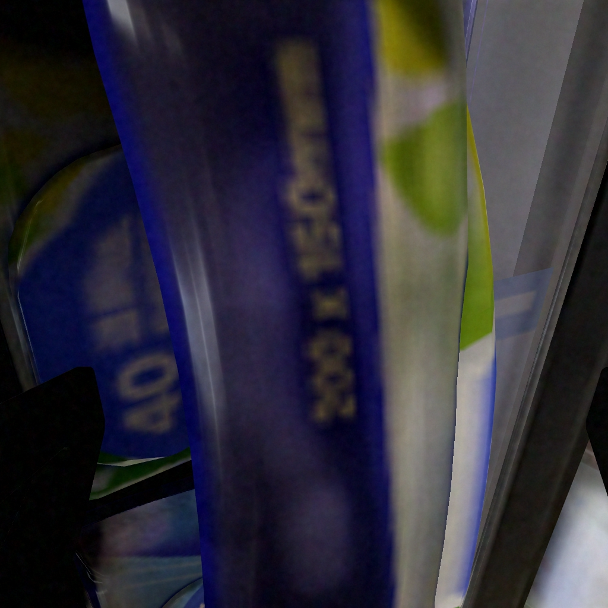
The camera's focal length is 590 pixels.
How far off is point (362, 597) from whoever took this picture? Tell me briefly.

About 0.097 meters.

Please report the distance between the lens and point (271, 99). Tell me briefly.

0.059 meters.

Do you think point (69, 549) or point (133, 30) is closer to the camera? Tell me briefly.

Point (133, 30) is closest.

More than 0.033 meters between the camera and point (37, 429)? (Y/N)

Y

